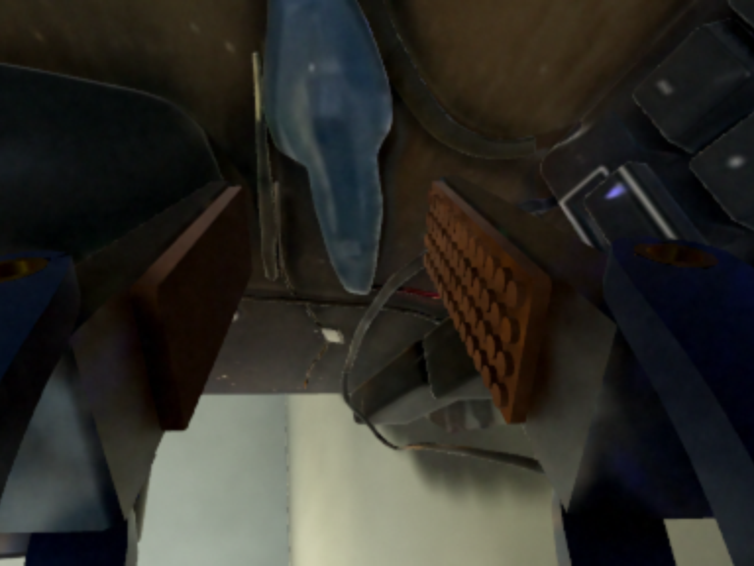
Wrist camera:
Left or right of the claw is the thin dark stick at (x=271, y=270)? left
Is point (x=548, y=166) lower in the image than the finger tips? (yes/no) no
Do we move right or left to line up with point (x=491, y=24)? right
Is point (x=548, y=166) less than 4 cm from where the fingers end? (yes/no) no
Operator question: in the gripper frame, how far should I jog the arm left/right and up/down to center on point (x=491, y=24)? 3.2 cm right, 4.1 cm up
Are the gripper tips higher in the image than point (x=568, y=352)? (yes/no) yes
